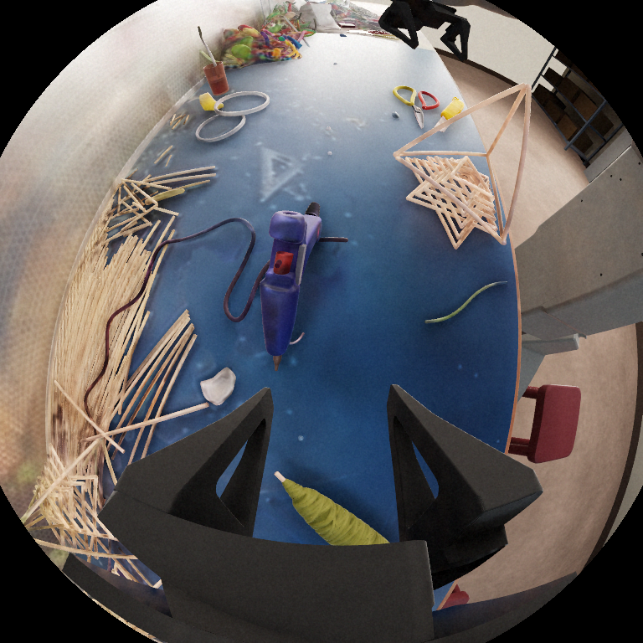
Prompt: i need the depth for the short loose sticks at (127, 232)
Report lengths in cm. No need to be exact.
Response: 24 cm.

Prompt: i need the depth for the scissors at (420, 116)
Report lengths in cm. No need to be exact.
Response: 29 cm.

Prompt: i need the depth for the stick ornament at (99, 441)
Report lengths in cm. No need to be exact.
Response: 18 cm.

Prompt: i need the depth for the surface at (535, 353)
Report lengths in cm. No need to be exact.
Response: 59 cm.

